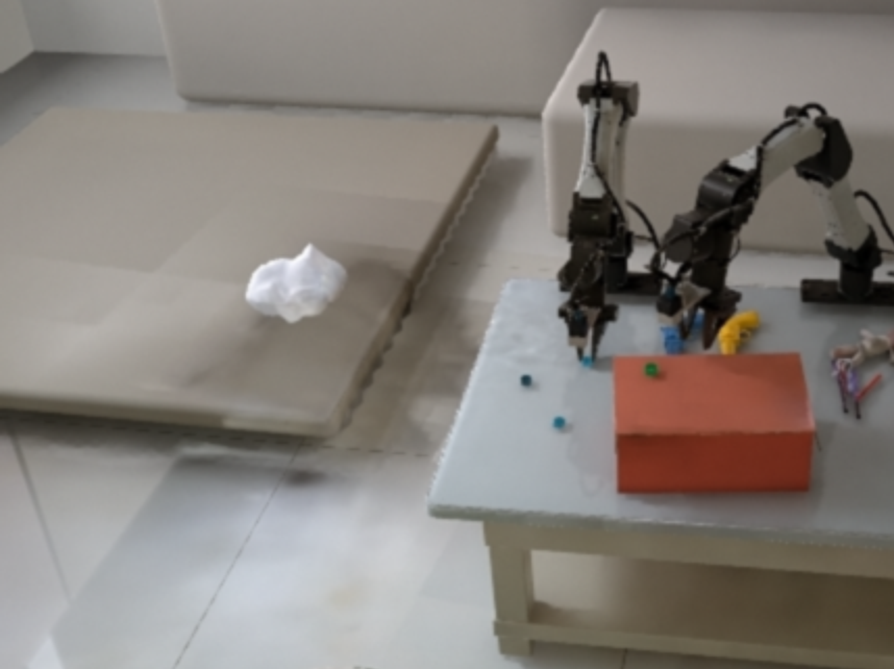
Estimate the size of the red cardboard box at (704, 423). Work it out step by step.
Physical span ~ 30.2 cm
Endpoints: (615, 425), (814, 421)
Span in the image = sqrt((814 - 615)**2 + (425 - 421)**2) = 199 px
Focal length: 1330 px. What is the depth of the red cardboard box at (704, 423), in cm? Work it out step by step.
Depth = focal length * physical span / span in the image = 1330 * 30.2 / 199 = 201.8 cm
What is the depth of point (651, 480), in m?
2.064
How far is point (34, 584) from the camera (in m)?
2.588
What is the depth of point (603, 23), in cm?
387.9
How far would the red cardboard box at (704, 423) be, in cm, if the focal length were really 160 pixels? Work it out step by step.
Depth = focal length * physical span / span in the image = 160 * 30.2 / 199 = 24.3 cm
